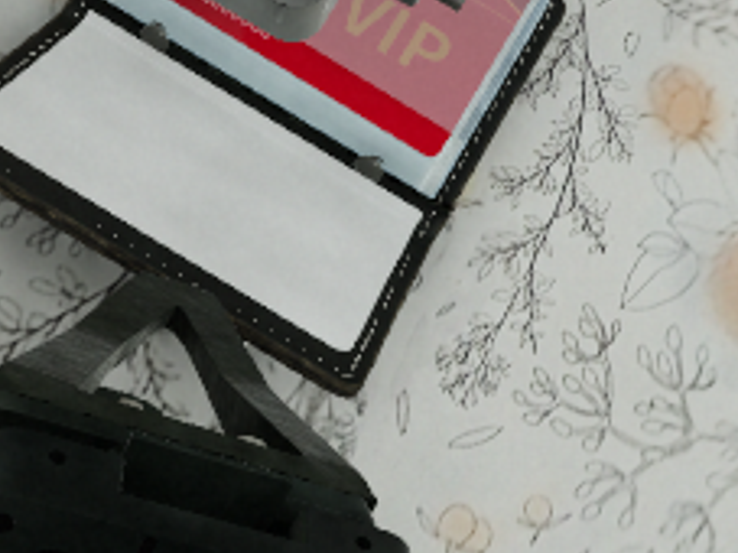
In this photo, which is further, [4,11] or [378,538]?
[4,11]

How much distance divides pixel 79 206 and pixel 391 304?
0.073 m

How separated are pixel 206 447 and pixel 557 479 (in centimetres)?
15.0

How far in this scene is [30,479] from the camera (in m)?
0.193

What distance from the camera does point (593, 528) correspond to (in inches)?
14.12

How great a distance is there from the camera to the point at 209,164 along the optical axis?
340mm

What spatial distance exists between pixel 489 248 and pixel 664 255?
0.153 feet

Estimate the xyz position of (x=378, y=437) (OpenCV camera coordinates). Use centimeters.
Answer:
(0.2, 3.9, 35.4)

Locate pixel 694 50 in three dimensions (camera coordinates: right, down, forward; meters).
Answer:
(0.087, -0.060, 0.397)

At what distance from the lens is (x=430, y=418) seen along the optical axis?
0.358 meters

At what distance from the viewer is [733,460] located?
0.370 metres

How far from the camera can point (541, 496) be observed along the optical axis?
35.8 centimetres

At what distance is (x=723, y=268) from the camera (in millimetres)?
383

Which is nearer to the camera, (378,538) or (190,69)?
(378,538)

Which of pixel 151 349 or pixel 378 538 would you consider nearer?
pixel 378 538

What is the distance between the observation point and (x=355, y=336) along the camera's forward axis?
1.043 feet

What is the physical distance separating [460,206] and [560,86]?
4.4cm
